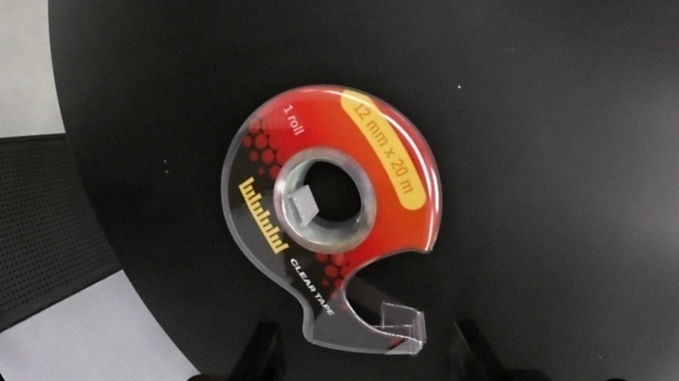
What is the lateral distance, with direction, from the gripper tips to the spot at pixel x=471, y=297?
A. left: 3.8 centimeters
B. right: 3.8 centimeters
B.
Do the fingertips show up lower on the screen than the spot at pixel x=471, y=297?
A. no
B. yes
B.
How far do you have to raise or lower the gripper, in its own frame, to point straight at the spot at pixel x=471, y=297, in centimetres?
up: 1.2 centimeters
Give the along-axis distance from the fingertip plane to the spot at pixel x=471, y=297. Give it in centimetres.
0.9 centimeters
